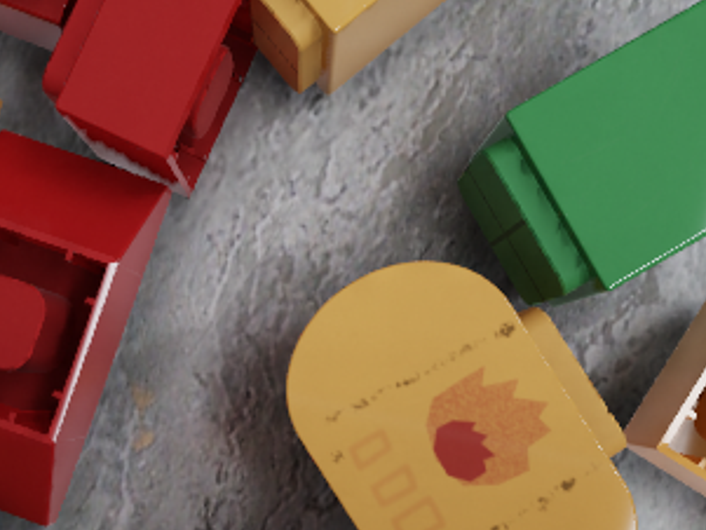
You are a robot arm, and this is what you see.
Estimate depth: the spot at 19,130. A rough figure will do. Reply in plain English.
18 centimetres from the camera.
distance from camera to the yellow round toy brick at 439,362? A rough figure will do. Reply in plain English.
14 centimetres, roughly.
Tell me if the spot at 442,50 is nearer to the camera than 35 centimetres. Reply YES or NO.
YES
Along the viewing direction, how far away is the spot at 144,212? A rough figure will do. Reply in plain English.
Maybe 16 centimetres.
depth from camera for the spot at 226,270
A rough figure will do. Reply in plain English.
Maybe 18 centimetres.
Depth to the spot at 360,162, please. A rough figure will do. Reply in plain English.
It's about 18 centimetres away.
What is the distance between the camera and the spot at 526,451? A rough figure will do. Reply in plain English.
I'd say 14 centimetres.
